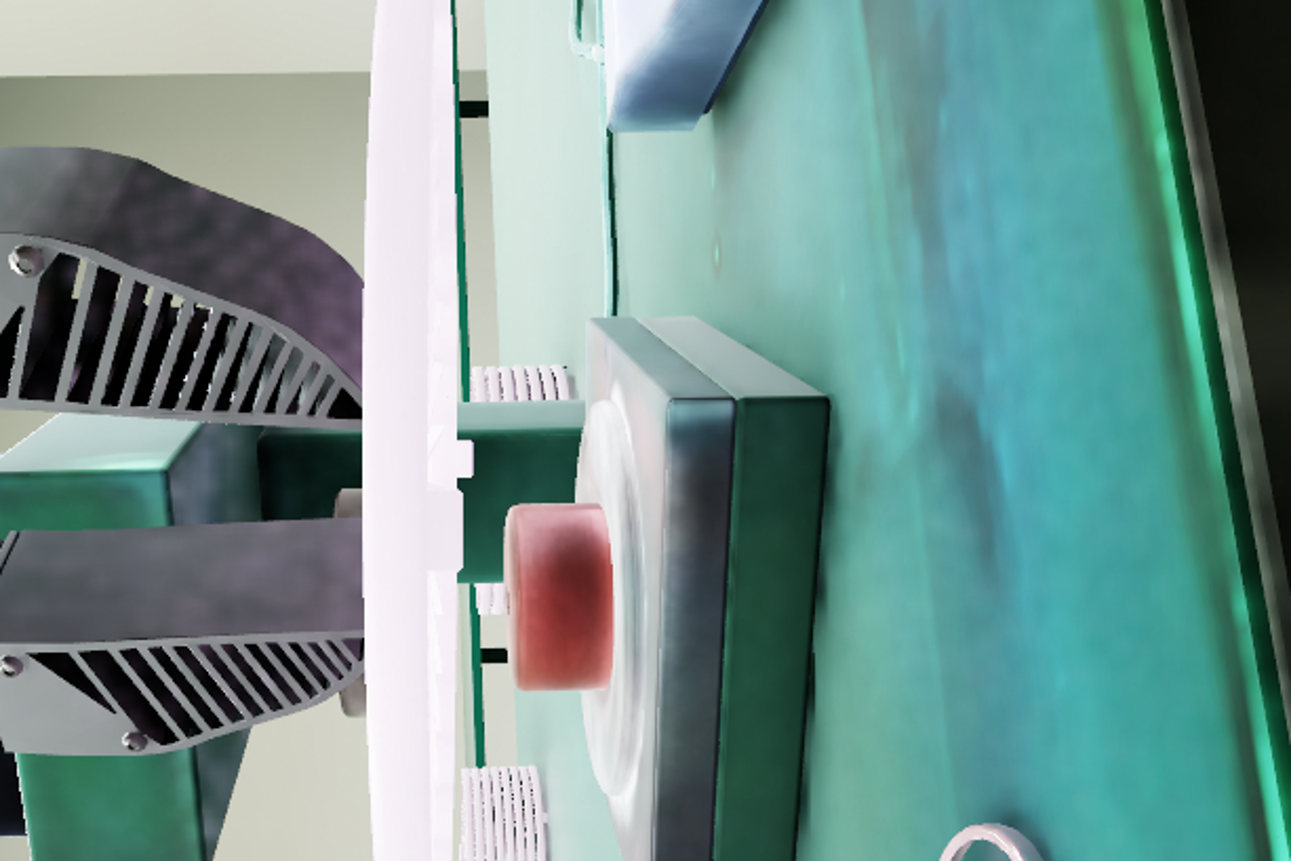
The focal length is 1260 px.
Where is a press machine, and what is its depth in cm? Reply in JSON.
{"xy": [689, 651], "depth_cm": 26.0}
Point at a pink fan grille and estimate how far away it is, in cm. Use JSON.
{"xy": [413, 813], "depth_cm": 11.6}
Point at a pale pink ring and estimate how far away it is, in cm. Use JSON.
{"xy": [1003, 836], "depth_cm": 17.0}
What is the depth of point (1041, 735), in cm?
16.6
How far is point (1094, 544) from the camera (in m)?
0.151
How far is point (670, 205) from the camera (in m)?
0.402
